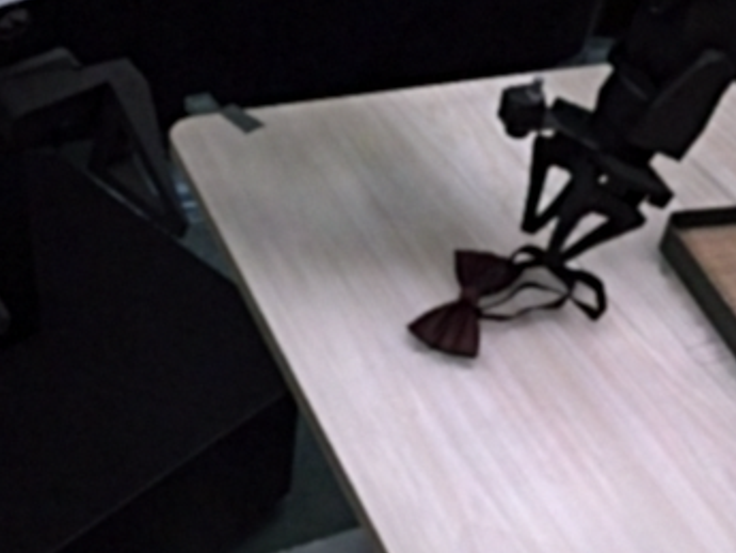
What's the distance from my viewpoint to the dark red bow tie @ (457,319) (centimetres)? Number only.
=> 80.5
What's the distance from my viewpoint to the point at (485,48) (centimetres)? Number only.
=> 206.2
What's the distance from my viewpoint to the point at (199,122) (centimetres)? Number only.
=> 98.4
What's the distance from my viewpoint to the point at (26,77) (centimetres)? Number only.
=> 53.5
What's the distance from my viewpoint to the point at (468,334) (centimetres)? Number only.
=> 79.2
What's the distance from my viewpoint to the point at (579,274) (centimetres)? Number only.
=> 85.3
Is the point at (440,54) nearer the camera than the point at (9,359), or is it the reverse?
=> point at (9,359)
How far is the point at (9,359) from the dark red bow tie @ (457,319) (centimetres)? Number only.
=> 68.9
